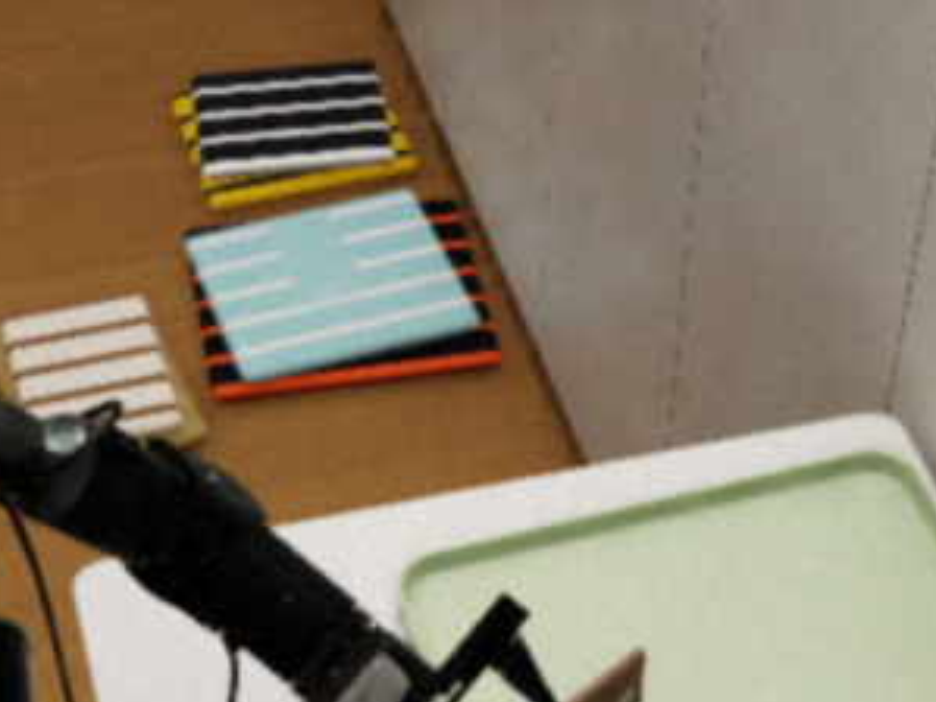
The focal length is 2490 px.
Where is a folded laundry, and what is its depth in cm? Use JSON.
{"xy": [345, 352], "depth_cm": 286.8}
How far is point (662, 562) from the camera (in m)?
1.694
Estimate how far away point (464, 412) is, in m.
2.867
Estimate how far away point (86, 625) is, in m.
1.654
